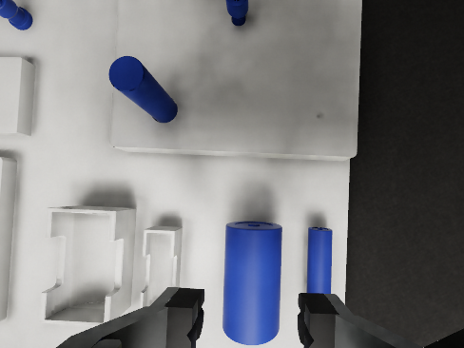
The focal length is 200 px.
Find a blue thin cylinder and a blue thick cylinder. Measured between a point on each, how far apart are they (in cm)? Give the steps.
Blue thin cylinder: at (320, 236), depth ≈ 11.9 cm
Blue thick cylinder: at (254, 311), depth ≈ 10.0 cm
Difference in the image plane ≈ 5.2 cm
Depth difference = 11.9 - 10.0 = 1.9 cm
Total distance = sqrt(difference in the image plane^2 + depth difference^2) = sqrt(5.2^2 + 1.9^2) = 5.5 cm
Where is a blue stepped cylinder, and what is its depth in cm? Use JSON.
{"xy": [25, 17], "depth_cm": 13.5}
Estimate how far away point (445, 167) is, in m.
0.140
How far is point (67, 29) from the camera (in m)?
0.138
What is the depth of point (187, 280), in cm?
13.3
